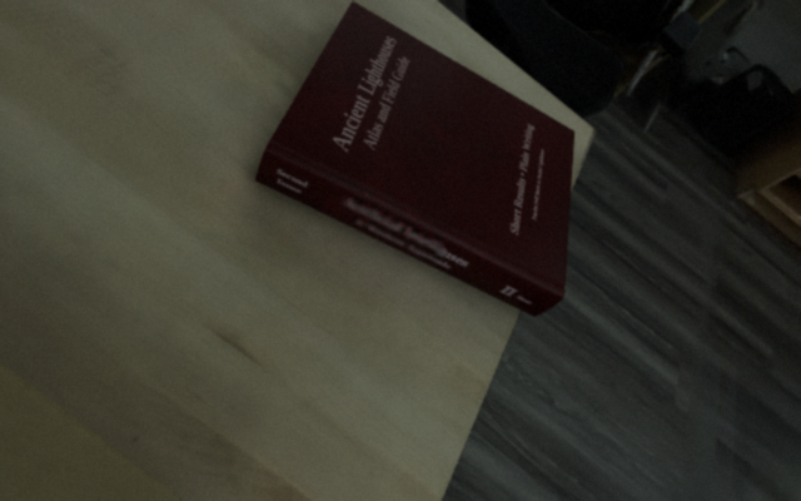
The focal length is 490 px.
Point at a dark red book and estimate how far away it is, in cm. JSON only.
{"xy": [431, 193], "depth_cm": 36.0}
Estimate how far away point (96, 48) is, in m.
0.342
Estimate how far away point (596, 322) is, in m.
1.686
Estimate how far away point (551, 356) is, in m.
1.534
